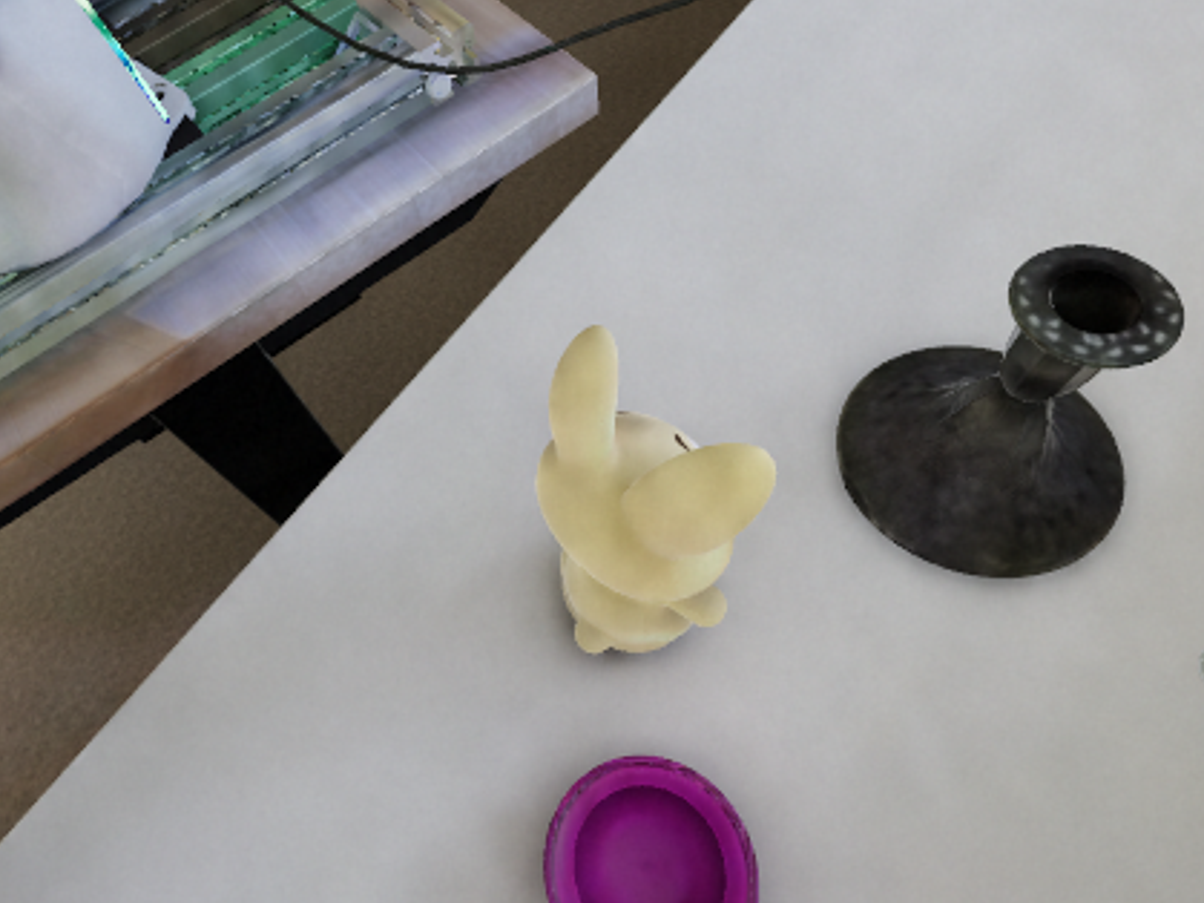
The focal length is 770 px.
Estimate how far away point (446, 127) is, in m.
0.468
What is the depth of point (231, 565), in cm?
129.3
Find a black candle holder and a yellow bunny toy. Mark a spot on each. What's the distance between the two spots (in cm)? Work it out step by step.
Black candle holder: at (1012, 424), depth ≈ 25.0 cm
Yellow bunny toy: at (604, 501), depth ≈ 20.1 cm
Gap in the image plane ≈ 14.1 cm
Depth gap = 25.0 − 20.1 = 4.9 cm
Distance = √(gap in the image plane² + depth gap²) = √(14.1² + 4.9²) = 14.9 cm
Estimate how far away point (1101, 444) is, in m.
0.278
